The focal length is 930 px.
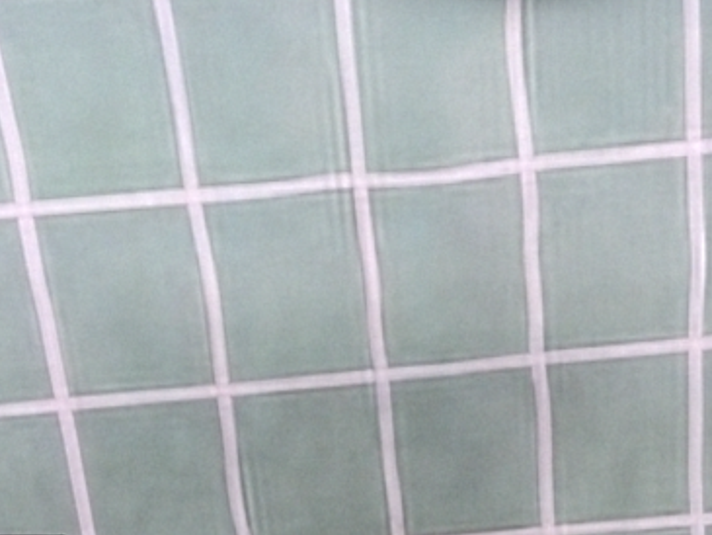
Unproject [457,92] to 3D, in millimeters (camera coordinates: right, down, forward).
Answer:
(23, -39, 207)

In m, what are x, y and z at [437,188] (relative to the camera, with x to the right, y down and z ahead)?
(0.019, -0.018, 0.212)

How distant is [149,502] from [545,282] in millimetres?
112

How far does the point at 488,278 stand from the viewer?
0.217m

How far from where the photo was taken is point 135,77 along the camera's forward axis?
0.693 feet

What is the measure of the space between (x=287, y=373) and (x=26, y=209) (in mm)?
70

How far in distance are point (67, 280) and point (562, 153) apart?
0.387ft

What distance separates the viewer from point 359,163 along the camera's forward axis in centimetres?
21.2

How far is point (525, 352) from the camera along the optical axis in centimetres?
22.1

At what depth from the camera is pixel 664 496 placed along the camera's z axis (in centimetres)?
22.7

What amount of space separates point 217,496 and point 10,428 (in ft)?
0.170

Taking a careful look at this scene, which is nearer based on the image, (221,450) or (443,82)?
(443,82)

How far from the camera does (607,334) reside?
21.9 cm

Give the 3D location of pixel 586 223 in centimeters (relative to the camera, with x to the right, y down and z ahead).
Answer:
(5.4, -1.0, 21.3)

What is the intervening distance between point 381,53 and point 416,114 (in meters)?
0.015

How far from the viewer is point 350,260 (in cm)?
21.7

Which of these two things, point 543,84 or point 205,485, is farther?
point 205,485

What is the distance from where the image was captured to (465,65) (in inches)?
8.11

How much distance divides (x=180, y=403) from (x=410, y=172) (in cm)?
7.9

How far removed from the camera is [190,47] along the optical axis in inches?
8.22
